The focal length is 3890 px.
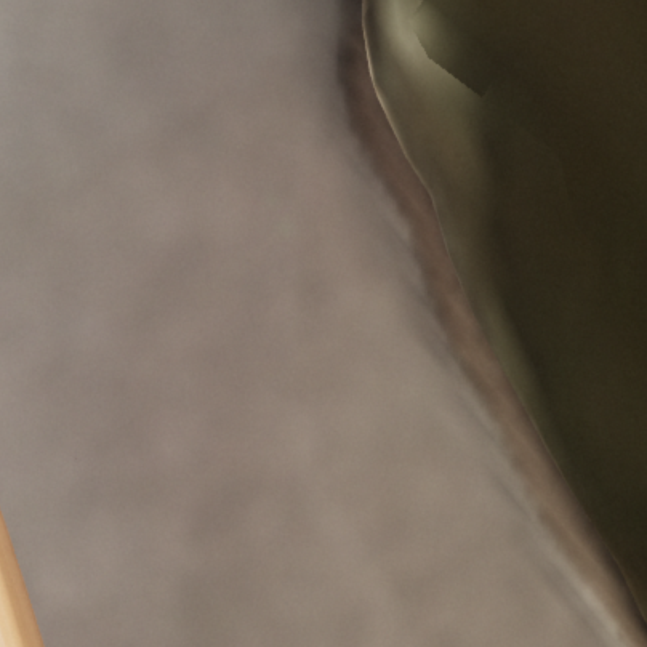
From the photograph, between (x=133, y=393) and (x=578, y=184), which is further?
(x=133, y=393)

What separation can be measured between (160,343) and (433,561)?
5.6 centimetres

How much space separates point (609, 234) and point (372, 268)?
0.087 metres

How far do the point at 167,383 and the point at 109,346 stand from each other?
0.036 ft

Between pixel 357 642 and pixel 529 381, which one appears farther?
pixel 357 642

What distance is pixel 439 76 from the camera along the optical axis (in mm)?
567

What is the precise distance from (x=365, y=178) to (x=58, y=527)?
0.246ft

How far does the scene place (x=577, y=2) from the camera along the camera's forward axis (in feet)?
1.813

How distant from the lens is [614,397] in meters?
0.556

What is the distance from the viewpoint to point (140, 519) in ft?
2.055

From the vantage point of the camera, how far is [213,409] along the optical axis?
0.627 meters

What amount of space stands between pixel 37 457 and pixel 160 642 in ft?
0.118

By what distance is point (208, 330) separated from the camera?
24.71 inches

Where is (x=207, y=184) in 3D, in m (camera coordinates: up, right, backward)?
(0.022, -0.019, -0.629)

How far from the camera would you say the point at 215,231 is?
2.061ft

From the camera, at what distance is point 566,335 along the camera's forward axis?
1.853ft

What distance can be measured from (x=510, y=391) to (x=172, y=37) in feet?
0.260

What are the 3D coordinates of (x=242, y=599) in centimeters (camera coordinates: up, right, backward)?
(-4.4, -1.3, -62.4)

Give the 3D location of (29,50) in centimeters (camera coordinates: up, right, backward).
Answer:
(4.4, -4.8, -63.1)

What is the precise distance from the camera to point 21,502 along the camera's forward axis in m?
0.628

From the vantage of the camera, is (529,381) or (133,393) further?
(133,393)
